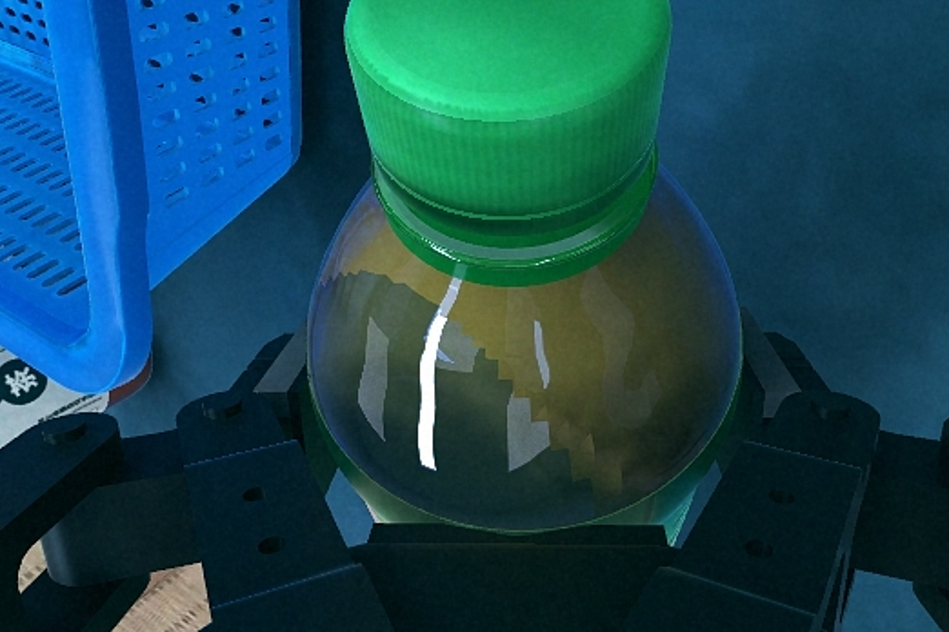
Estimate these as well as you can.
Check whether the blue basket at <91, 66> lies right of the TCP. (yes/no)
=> no
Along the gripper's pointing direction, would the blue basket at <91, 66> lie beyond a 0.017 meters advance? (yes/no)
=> yes
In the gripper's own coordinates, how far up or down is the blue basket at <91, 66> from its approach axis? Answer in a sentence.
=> Relative to where the jaws point in the wrist view, the blue basket at <91, 66> is 0.049 meters up.
